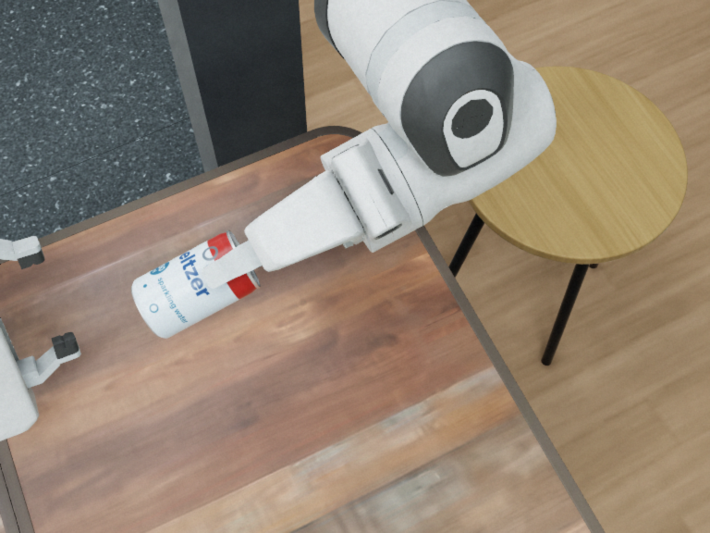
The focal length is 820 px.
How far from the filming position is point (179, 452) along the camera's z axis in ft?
2.438

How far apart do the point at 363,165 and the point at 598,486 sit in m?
1.063

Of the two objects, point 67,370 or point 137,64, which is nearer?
point 67,370

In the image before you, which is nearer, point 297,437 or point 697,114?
point 297,437

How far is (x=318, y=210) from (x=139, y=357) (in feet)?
1.027

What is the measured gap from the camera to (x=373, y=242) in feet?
2.047

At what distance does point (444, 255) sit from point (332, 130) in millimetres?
769

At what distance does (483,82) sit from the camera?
1.770 ft

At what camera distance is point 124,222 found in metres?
0.848

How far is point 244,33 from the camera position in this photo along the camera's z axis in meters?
0.974

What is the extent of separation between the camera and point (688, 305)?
1.592 m

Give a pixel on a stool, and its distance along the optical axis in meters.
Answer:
[602,169], 1.199 meters

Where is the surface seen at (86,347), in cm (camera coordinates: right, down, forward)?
(-25.8, 7.8, 78.7)

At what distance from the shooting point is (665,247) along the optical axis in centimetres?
164.8

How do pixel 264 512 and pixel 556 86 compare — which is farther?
pixel 556 86

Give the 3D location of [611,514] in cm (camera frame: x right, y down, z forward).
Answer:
(44.2, 42.6, 141.5)

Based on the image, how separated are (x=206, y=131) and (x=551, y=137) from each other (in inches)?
24.18

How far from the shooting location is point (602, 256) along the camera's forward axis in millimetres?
1136
